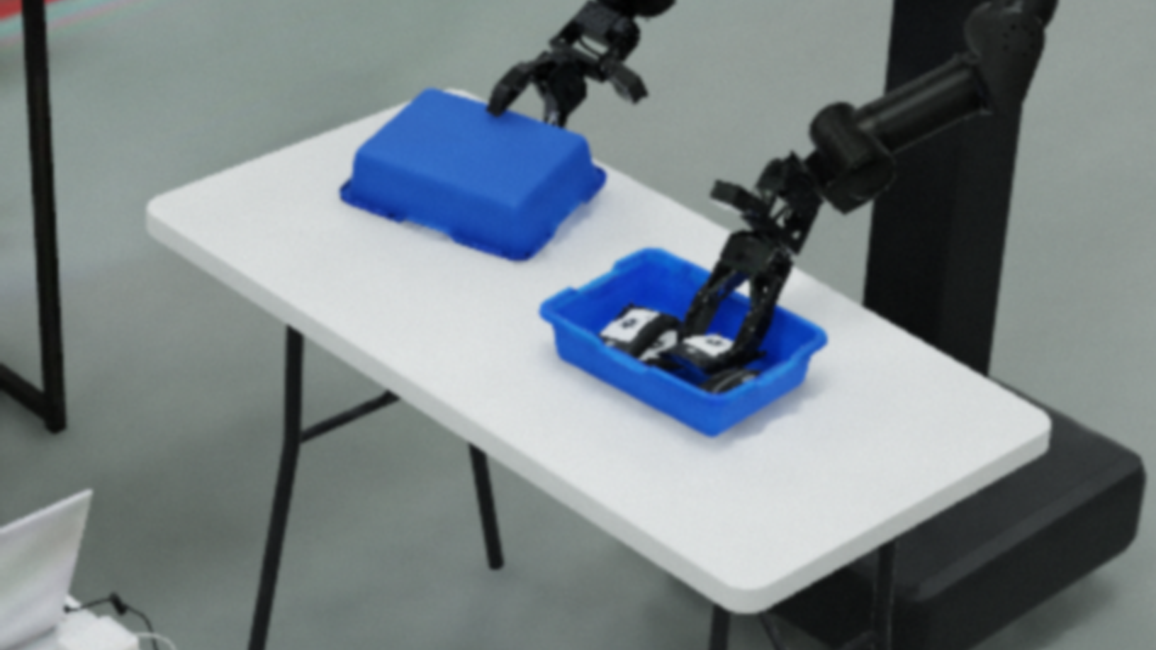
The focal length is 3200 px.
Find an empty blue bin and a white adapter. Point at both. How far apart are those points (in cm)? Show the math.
Empty blue bin: at (427, 154), depth ≈ 445.0 cm
White adapter: at (113, 643), depth ≈ 366.5 cm
Gap in the image plane ≈ 64.8 cm
Depth gap = 445.0 - 366.5 = 78.5 cm
Straight-line distance = sqrt(gap in the image plane^2 + depth gap^2) = sqrt(64.8^2 + 78.5^2) = 101.8 cm
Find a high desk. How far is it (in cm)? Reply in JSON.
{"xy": [52, 402], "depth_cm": 526.9}
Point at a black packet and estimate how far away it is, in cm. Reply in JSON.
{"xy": [714, 346], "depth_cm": 412.6}
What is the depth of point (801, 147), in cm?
636.8
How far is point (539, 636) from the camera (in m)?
4.93
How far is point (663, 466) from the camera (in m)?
3.99
